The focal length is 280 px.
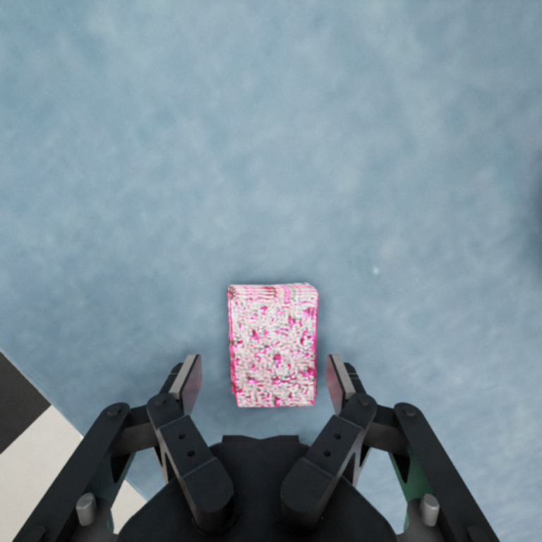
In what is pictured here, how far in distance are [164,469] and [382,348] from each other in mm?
165

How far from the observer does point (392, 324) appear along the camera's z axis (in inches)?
8.29

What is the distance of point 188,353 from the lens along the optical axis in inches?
8.53

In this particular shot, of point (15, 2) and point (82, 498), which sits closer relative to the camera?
point (82, 498)

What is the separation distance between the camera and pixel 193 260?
19.7 centimetres

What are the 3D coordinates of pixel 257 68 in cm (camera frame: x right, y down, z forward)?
(-0.8, -11.9, 16.6)

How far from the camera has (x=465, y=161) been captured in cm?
18.0

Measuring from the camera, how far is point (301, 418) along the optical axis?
0.765 ft

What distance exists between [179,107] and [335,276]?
14.8cm

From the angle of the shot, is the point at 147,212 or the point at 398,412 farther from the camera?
the point at 147,212

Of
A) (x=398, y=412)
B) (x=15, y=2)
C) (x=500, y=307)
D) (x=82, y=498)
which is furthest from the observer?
(x=500, y=307)

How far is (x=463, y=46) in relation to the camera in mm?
163

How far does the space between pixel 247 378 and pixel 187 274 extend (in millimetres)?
87

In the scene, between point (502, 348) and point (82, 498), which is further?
point (502, 348)

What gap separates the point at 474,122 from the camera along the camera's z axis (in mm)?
174

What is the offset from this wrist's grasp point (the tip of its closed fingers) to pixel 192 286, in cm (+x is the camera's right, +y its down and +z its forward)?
(-5.2, -4.8, 2.2)

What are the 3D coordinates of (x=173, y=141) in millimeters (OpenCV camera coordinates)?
(-61, -81, 176)

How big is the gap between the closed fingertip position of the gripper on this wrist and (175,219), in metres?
0.112

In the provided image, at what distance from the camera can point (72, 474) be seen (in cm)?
9.7

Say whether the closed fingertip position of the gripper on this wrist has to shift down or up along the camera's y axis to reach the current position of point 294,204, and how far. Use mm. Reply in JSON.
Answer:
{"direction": "up", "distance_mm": 104}

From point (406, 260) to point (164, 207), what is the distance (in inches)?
6.72

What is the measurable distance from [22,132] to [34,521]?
20.3cm

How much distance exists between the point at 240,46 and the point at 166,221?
0.114 metres

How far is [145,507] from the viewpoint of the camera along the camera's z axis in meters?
0.089

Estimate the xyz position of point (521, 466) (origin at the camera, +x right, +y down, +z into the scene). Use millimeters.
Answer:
(221, 173, 248)

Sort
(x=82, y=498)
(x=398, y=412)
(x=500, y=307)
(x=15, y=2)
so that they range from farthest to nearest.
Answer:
(x=500, y=307) → (x=15, y=2) → (x=398, y=412) → (x=82, y=498)

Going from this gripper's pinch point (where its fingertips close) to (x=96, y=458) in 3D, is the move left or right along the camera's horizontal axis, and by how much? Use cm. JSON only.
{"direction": "left", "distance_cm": 6.0}
